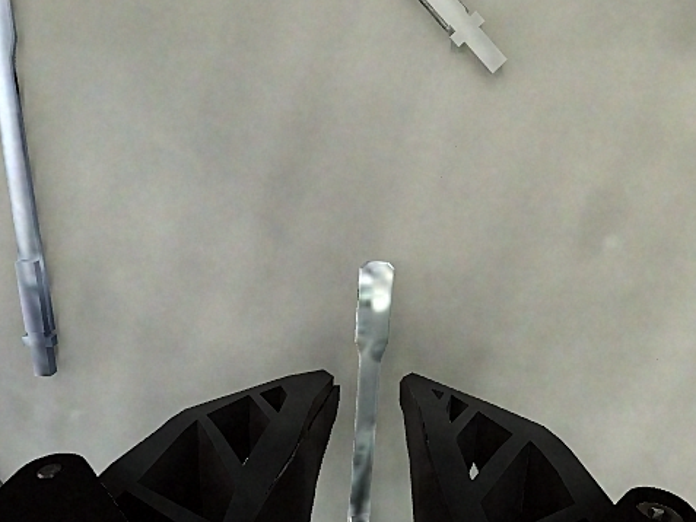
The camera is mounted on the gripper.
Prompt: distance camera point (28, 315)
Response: 13.2 cm

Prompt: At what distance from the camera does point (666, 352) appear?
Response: 12.6 cm

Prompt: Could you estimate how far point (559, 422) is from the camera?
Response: 13.3 cm

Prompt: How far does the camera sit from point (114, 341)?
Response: 13.6 cm

